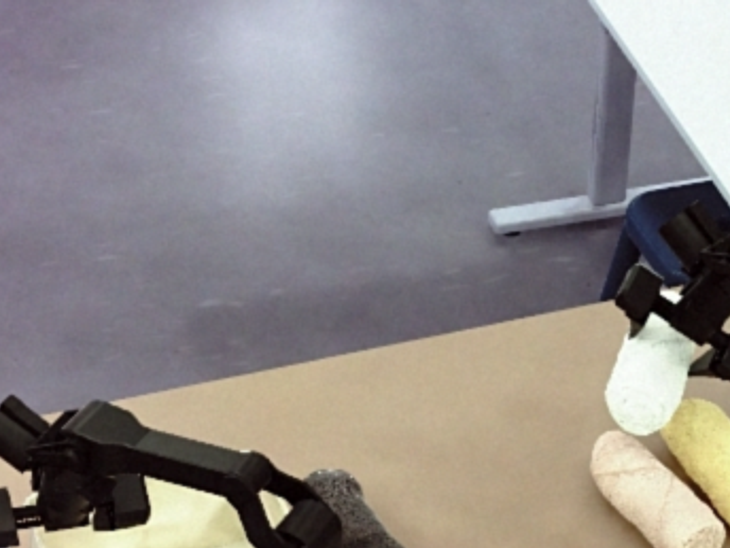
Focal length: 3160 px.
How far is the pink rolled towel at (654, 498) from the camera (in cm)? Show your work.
Real size: about 7.8 cm
Opposite edges: (631, 522), (676, 477)
Size in the image = sqrt((676 - 631)^2 + (522 - 477)^2) = 64 px
Depth = focal length * real size / size in the image = 3160 * 7.8 / 64 = 385.1 cm
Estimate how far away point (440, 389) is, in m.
4.076
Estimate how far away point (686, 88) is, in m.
4.696
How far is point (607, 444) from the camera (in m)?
3.887
